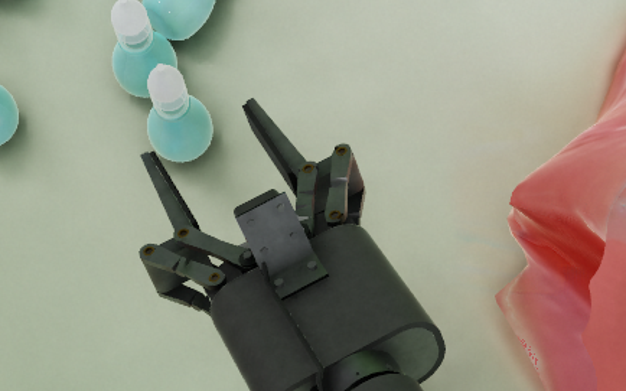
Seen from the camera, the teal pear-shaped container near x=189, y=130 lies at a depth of 1.26 meters.
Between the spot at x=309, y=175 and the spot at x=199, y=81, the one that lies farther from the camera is the spot at x=199, y=81.
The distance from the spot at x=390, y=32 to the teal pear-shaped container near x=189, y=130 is 0.14 meters.
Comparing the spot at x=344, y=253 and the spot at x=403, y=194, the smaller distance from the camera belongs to the spot at x=344, y=253.
